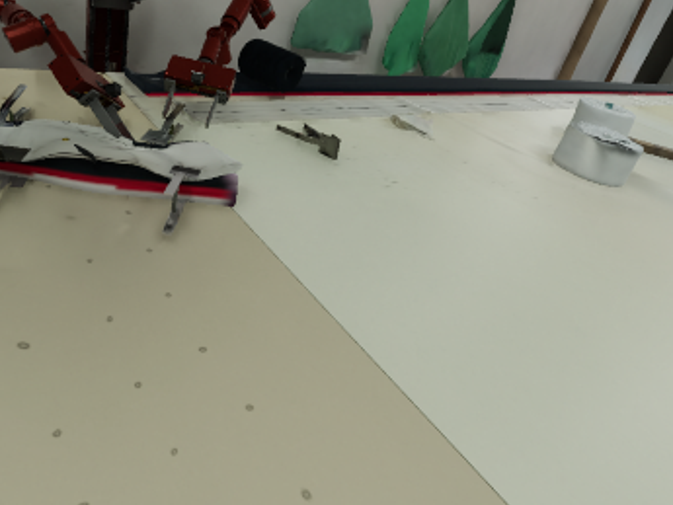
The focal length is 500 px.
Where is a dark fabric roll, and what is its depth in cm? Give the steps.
Position in the image: (274, 61)
Edges: (240, 52), (300, 77)
Size in pixels = √((300 - 240)² + (77 - 52)²) = 65 px
Actual size ≈ 20.1 cm
Distance = focal length × actual size / size in pixels = 500 × 20.1 / 65 = 154.6 cm
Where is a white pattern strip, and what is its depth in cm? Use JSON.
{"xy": [406, 104], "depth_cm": 183.7}
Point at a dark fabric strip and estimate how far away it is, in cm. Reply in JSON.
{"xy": [375, 80], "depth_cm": 195.5}
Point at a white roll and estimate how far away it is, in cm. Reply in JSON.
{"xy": [574, 156], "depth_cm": 152.7}
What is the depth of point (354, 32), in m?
2.81
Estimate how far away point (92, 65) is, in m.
1.82
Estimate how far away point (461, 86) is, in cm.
218.9
